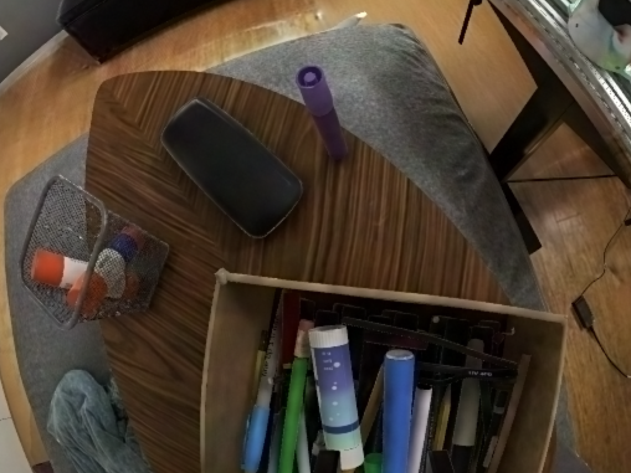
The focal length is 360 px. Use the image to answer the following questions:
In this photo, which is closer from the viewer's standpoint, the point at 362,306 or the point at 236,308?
the point at 236,308

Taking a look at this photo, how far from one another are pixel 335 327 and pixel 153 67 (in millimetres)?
1782

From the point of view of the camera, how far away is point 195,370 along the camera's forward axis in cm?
30.5

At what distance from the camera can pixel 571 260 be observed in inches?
42.54

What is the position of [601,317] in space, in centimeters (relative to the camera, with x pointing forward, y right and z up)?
(101.8, 105.7, -30.9)

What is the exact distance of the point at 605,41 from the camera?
0.373 metres

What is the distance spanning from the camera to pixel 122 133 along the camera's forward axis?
1.208 feet

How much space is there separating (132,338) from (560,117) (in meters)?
0.789

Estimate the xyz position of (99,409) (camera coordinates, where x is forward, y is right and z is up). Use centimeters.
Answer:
(73.2, -56.1, -42.1)

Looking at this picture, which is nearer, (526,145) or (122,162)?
(122,162)

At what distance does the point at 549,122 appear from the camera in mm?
613

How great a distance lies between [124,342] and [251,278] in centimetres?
22.2

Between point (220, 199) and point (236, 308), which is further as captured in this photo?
point (220, 199)

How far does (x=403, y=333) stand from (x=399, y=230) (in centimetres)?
11.2

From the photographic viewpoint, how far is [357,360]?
24.3cm

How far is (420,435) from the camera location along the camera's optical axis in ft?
0.673

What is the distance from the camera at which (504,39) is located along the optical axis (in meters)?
1.289
